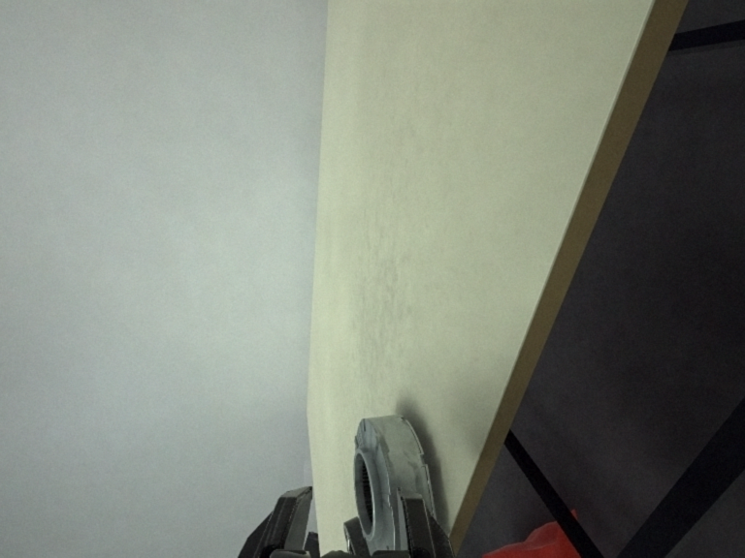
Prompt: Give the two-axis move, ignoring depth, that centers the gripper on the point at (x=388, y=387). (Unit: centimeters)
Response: 2.4 cm right; 0.4 cm up

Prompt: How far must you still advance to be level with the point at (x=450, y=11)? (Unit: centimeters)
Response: 3.4 cm

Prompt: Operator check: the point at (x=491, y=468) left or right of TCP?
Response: right

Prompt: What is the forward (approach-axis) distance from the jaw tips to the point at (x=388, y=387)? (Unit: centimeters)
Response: 15.4 cm

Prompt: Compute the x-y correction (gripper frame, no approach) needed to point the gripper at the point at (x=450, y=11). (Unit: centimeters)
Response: 5.6 cm right; 26.7 cm up

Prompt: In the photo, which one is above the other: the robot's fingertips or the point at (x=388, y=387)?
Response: the point at (x=388, y=387)

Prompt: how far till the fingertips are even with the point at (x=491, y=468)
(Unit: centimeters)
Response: 2.3 cm

